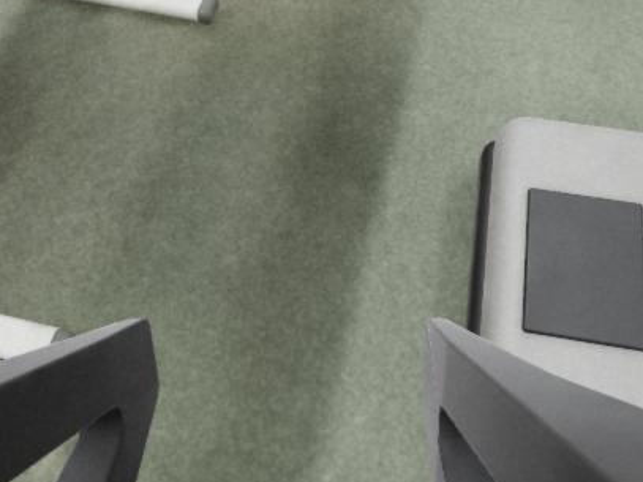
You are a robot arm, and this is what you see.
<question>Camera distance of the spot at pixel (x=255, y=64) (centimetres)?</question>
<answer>109.3 cm</answer>
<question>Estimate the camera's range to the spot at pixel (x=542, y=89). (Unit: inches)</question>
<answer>41.4 in</answer>
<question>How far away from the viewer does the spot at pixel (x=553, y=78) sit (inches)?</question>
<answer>41.8 in</answer>
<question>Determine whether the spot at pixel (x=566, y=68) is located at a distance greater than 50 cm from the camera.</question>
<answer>yes</answer>
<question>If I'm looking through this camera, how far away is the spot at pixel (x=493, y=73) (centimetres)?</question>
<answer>107.0 cm</answer>
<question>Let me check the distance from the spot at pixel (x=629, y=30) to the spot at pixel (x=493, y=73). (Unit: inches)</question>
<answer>12.0 in</answer>
